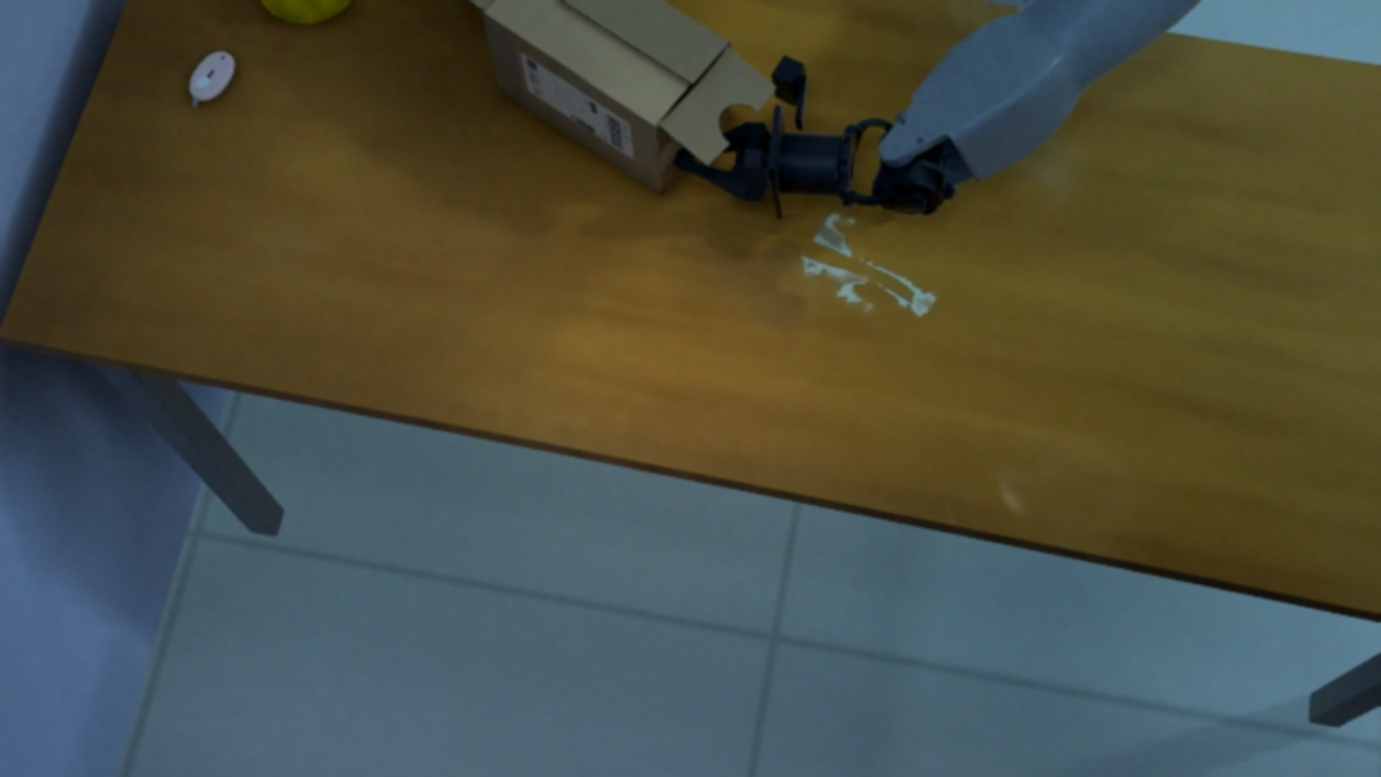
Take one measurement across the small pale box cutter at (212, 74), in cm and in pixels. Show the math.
Physical size: about 6.0 cm
Edge pixels: (192, 100), (229, 54)
Apparent size = sqrt((229 - 192)^2 + (100 - 54)^2) = 59 px
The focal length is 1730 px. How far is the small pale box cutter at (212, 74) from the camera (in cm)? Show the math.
Distance = focal length * physical size / apparent size = 1730 * 6.0 / 59 = 175.9 cm
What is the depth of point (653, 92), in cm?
157.0
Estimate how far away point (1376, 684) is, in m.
2.017
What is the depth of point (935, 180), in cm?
157.6
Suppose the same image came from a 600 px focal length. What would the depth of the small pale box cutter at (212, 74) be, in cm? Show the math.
Distance = focal length * physical size / apparent size = 600 * 6.0 / 59 = 61.0 cm
